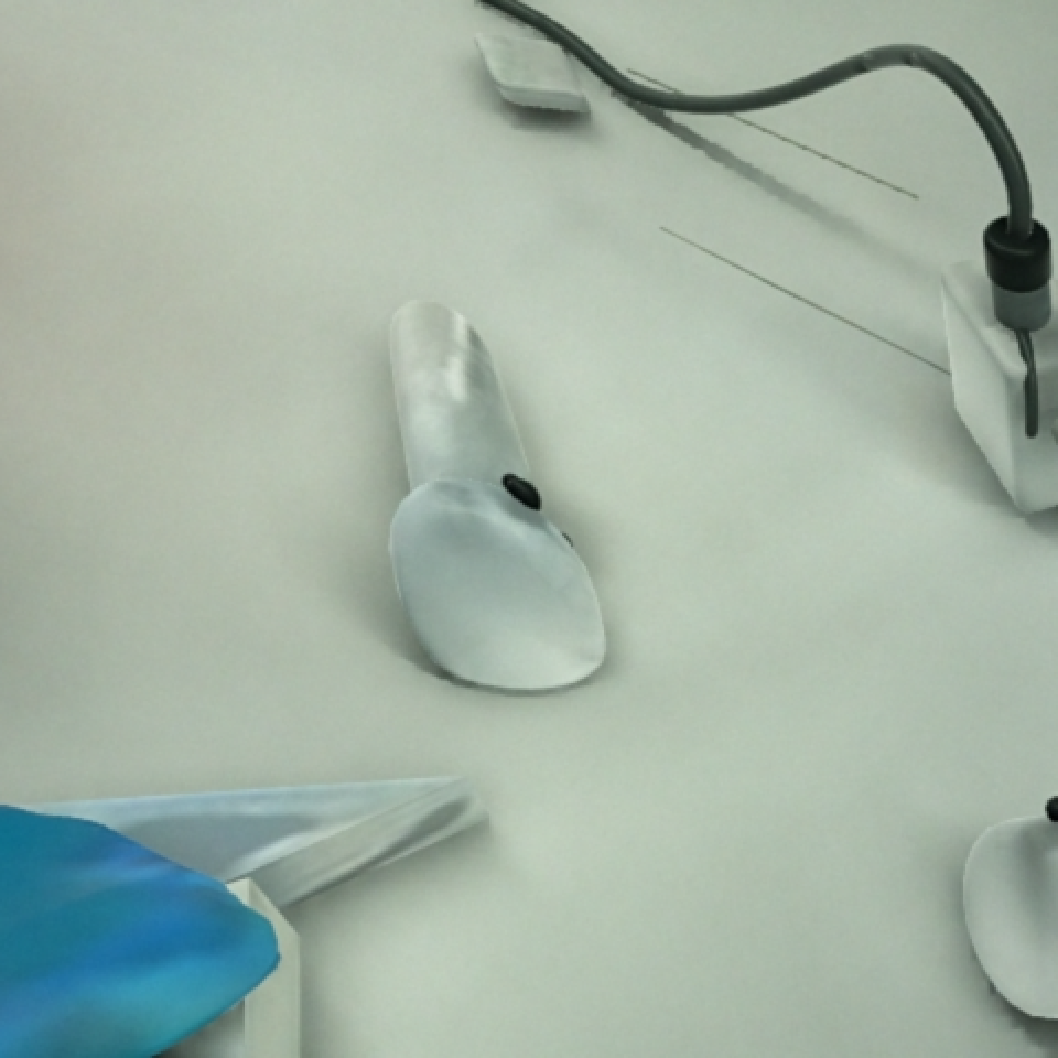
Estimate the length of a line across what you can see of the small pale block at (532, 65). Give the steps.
Physical span ≈ 2.5 cm
Opposite edges: (528, 105), (535, 39)
Apparent span = √((535 − 528)² + (105 − 39)²) = 66 px
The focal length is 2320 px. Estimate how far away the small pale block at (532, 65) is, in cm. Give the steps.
Depth = focal length × physical span ÷ apparent span = 2320 × 2.5 ÷ 66 = 87.9 cm
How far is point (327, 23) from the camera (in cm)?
90.5
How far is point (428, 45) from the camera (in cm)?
89.0
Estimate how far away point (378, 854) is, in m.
0.644
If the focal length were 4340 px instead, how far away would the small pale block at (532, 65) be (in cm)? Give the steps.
Depth = focal length × physical span ÷ apparent span = 4340 × 2.5 ÷ 66 = 164.4 cm
